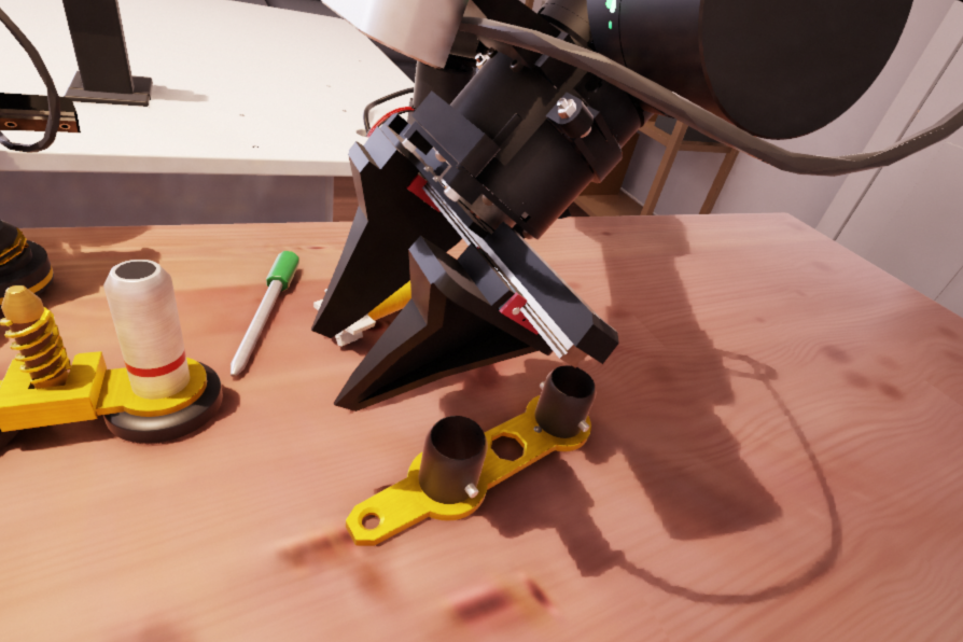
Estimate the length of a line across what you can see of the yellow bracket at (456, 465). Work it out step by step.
Real span ≈ 14.0 cm
Edges: (348, 532), (594, 382)
Apparent span = √((594 - 348)² + (532 - 382)²) = 288 px
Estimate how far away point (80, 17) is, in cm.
42.7
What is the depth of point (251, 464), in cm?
22.8
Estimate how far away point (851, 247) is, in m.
1.614
